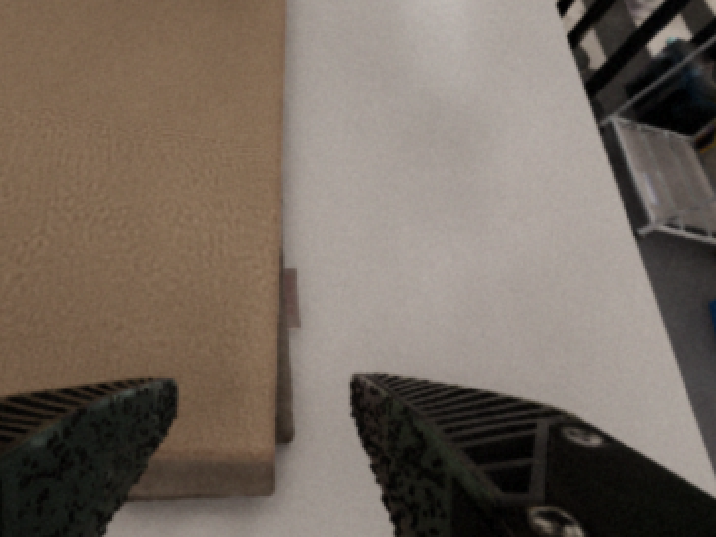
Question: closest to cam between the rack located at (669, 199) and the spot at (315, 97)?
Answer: the spot at (315, 97)

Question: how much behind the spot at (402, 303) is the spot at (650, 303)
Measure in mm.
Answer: ~53 mm

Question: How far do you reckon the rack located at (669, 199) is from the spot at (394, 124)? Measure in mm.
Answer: ~1781 mm

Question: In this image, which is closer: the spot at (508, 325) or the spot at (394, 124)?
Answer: the spot at (508, 325)

